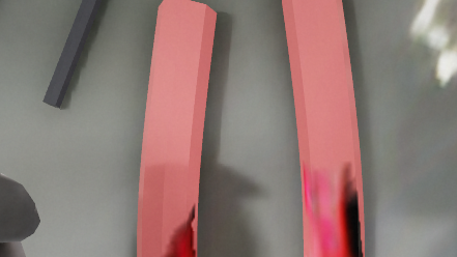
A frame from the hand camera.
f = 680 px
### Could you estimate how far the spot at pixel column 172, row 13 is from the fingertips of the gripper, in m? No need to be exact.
0.06 metres

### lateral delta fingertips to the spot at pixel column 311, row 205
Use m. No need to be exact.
Right: 0.01 metres

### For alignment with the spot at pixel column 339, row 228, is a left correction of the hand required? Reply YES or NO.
NO

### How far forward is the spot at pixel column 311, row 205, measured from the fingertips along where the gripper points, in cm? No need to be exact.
2 centimetres

